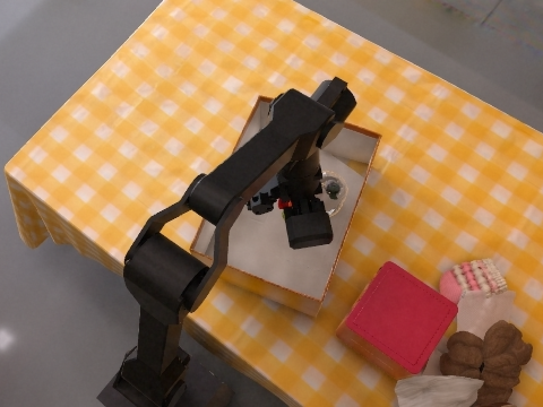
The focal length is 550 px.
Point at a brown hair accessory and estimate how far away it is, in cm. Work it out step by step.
Position in the image: (501, 337)
Edges: (455, 332), (519, 383)
Size in the image = sqrt((519 - 455)^2 + (383 - 332)^2) = 82 px
True size ≈ 11.7 cm
Distance from the camera = focal length * true size / size in the image = 550 * 11.7 / 82 = 78.5 cm
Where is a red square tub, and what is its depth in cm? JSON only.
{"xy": [371, 354], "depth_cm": 80.1}
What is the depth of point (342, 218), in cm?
92.9
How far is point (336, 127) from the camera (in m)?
0.656
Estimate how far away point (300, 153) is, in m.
0.630
